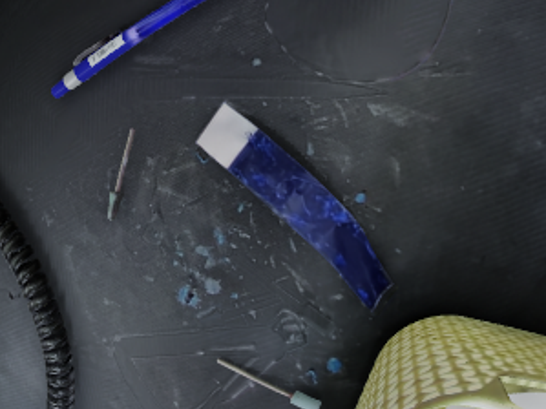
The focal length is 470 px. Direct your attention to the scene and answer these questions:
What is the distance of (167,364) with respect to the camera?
0.219 m

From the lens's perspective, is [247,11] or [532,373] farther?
[247,11]

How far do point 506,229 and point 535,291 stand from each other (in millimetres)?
32

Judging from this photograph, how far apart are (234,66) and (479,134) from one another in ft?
0.341

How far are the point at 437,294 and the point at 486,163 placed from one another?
5.8cm

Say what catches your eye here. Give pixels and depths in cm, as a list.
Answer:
- blue articulating paper strip [238,148]: 18.8 cm
- blue mechanical pencil [145,24]: 18.9 cm
- black coiled cord [0,218]: 21.8 cm

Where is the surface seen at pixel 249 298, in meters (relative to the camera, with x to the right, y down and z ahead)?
(-0.011, 0.041, 0.203)

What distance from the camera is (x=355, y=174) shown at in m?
0.184

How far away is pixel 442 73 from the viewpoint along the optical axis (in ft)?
0.558

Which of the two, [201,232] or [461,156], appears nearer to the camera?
[461,156]

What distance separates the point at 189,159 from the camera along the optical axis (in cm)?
20.0

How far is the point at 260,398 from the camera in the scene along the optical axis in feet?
0.690

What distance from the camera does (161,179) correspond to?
0.672 ft

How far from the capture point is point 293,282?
0.647 feet

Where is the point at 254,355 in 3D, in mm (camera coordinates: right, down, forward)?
(-10, 68, 207)

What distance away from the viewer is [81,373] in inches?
9.25

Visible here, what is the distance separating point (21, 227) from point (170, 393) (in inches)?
4.57
